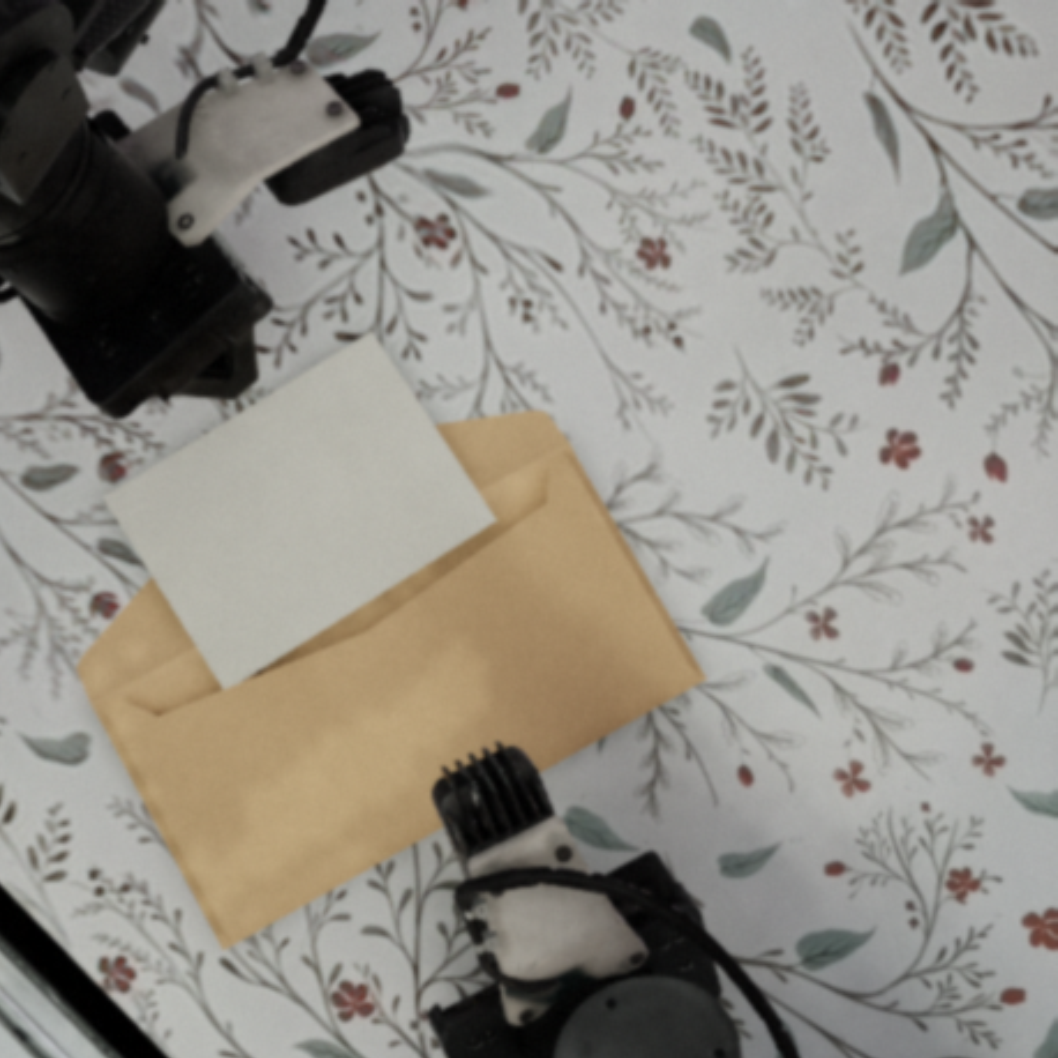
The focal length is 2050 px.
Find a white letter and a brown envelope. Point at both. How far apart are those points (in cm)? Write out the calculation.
White letter: at (366, 511), depth: about 82.9 cm
Brown envelope: at (525, 647), depth: about 81.8 cm
Difference across the image: about 8.3 cm
Depth difference = 82.9 - 81.8 = 1.1 cm
Total distance = sqrt(difference across the image^2 + depth difference^2) = sqrt(8.3^2 + 1.1^2) = 8.4 cm
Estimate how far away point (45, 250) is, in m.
0.645
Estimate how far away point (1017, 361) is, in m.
0.843
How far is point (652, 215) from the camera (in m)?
0.854
